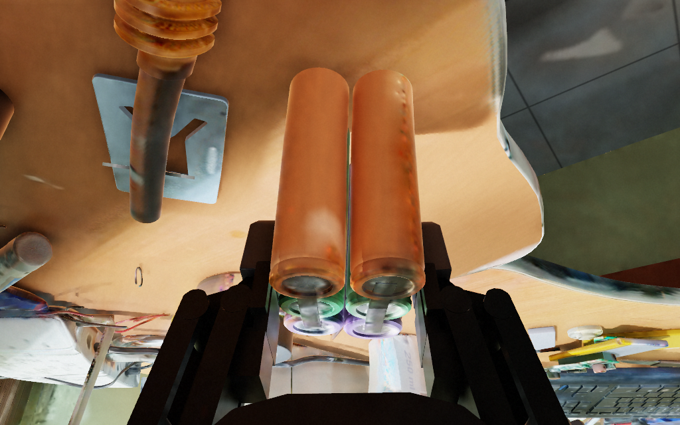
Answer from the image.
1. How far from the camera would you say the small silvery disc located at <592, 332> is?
It's about 447 mm away.
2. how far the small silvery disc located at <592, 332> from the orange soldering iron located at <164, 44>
The distance is about 467 mm.
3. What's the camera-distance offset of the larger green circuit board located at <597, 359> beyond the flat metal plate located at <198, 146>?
My estimate is 264 mm.
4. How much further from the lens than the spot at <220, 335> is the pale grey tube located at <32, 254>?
152 mm farther.
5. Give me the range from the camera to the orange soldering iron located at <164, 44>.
123 mm from the camera.
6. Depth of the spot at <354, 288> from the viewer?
Somewhere near 108 mm.
